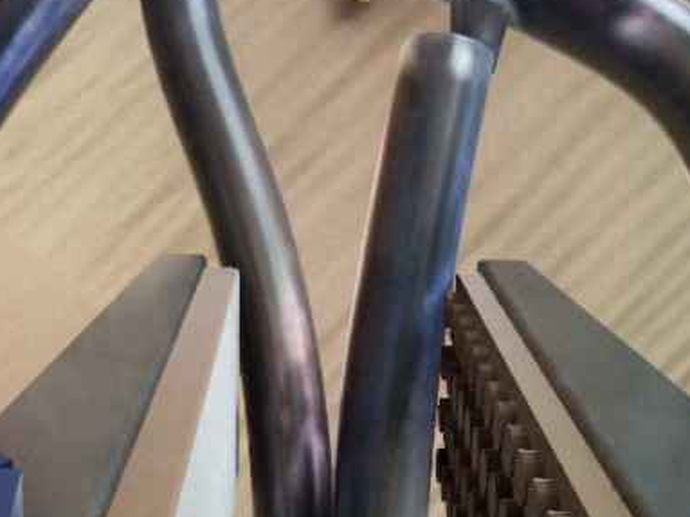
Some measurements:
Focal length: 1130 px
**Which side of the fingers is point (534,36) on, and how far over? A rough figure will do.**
right by 2 centimeters

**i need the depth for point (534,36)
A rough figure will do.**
11 centimeters

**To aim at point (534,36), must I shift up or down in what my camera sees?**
up

